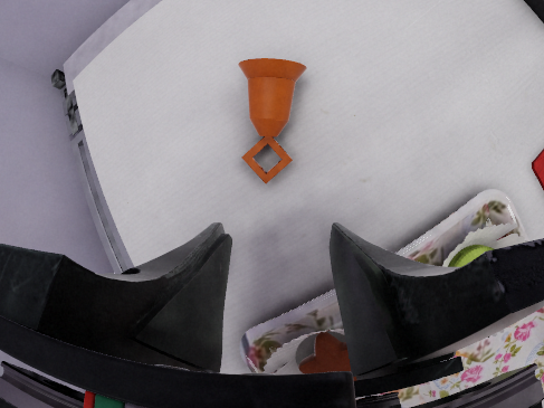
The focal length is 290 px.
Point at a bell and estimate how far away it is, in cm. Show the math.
Pixel: (265, 103)
Edge pixels: (272, 58), (272, 177)
Span in pixels = 177 - 58 = 119 px
True span ≈ 7.6 cm
Depth = focal length · true span / span in pixels = 290 · 7.6 / 119 = 18.5 cm
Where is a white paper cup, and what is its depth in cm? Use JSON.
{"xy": [471, 237], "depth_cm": 14.7}
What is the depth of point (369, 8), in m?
0.201
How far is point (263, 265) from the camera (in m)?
0.188
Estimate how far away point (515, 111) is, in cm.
17.1
